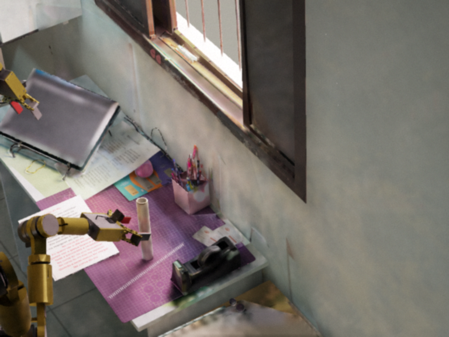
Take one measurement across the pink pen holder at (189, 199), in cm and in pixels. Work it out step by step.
Real span ≈ 11.1 cm
Endpoints: (174, 195), (208, 190)
Apparent span = √((208 - 174)² + (195 - 190)²) = 34 px
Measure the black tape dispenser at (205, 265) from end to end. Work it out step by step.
Real span ≈ 21.3 cm
Endpoints: (171, 282), (238, 249)
Apparent span = √((238 - 171)² + (282 - 249)²) = 75 px
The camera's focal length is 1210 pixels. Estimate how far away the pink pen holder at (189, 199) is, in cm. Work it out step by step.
Distance = focal length · real span / apparent span = 1210 · 11.1 / 34 = 395.0 cm
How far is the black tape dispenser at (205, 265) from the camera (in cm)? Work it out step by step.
Distance = focal length · real span / apparent span = 1210 · 21.3 / 75 = 343.6 cm
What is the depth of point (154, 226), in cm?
371.2
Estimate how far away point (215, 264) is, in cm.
350.1
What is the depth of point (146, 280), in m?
3.544
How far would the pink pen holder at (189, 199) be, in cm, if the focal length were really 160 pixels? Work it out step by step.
Distance = focal length · real span / apparent span = 160 · 11.1 / 34 = 52.2 cm
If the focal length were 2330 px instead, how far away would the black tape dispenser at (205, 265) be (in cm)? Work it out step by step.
Distance = focal length · real span / apparent span = 2330 · 21.3 / 75 = 661.7 cm
